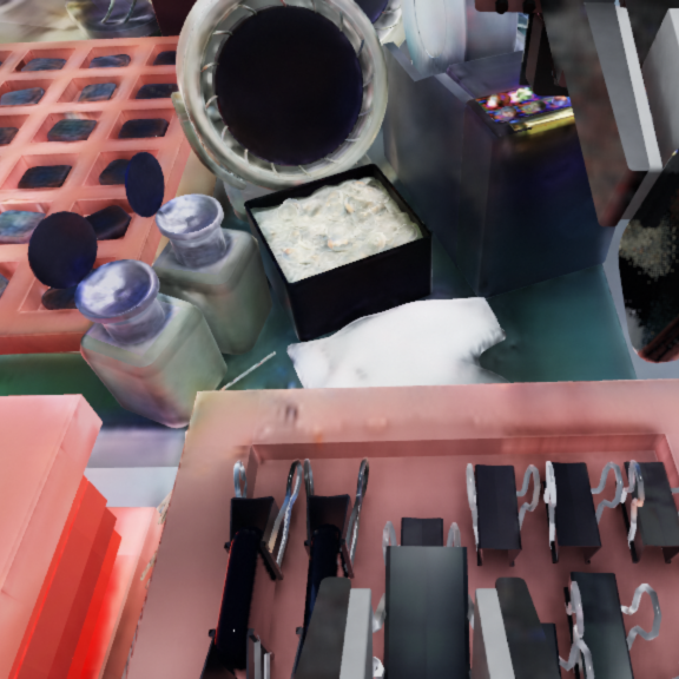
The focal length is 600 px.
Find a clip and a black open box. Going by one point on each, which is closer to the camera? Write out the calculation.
Clip: at (492, 512), depth ≈ 21.5 cm
Black open box: at (351, 287), depth ≈ 38.5 cm
Depths: 21.5 < 38.5
Closer: clip
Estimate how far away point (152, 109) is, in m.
0.566
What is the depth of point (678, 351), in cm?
12.1
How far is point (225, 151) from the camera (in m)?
0.423
